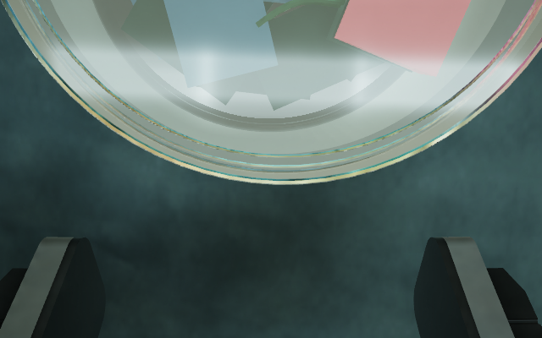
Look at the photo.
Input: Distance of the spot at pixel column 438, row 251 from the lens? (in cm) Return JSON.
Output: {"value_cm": 9.1}
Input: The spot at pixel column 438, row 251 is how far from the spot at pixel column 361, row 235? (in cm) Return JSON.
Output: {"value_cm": 6.7}
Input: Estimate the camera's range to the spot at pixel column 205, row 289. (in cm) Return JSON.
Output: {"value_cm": 16.3}
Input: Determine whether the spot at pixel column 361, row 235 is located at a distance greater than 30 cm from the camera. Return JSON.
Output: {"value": false}
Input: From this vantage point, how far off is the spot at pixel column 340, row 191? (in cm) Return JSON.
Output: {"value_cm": 15.5}
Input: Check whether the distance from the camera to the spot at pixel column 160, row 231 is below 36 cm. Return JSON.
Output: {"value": true}
